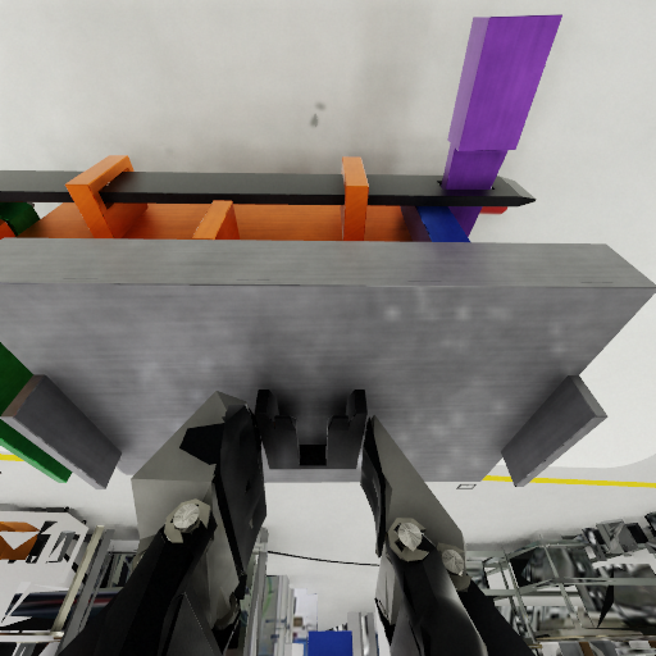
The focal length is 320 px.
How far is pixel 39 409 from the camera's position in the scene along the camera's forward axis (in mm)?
98

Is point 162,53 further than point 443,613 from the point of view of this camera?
Yes

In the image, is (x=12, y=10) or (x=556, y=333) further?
(x=12, y=10)

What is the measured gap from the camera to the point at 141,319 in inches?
3.34

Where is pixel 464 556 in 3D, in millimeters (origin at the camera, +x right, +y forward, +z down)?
(31, 73, 52)

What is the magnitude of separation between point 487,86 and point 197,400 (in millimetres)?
138

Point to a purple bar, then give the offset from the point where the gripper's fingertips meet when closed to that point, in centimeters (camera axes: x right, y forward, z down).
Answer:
[499, 86], offset (5.9, -2.1, -11.1)

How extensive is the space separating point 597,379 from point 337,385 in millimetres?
325

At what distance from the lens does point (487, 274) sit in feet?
0.269

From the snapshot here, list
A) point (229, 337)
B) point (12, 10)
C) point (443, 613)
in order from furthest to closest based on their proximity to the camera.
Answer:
1. point (12, 10)
2. point (229, 337)
3. point (443, 613)

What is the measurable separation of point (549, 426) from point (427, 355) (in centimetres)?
5.7

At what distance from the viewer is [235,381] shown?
0.104 m

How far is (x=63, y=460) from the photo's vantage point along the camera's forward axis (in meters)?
0.110

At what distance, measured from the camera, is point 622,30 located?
13.3cm

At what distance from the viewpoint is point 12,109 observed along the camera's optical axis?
15.0 centimetres

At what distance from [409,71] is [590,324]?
0.130 m

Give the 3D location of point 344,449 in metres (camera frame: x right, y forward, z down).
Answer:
(0.006, 0.119, 0.045)

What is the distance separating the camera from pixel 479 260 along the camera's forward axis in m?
0.087
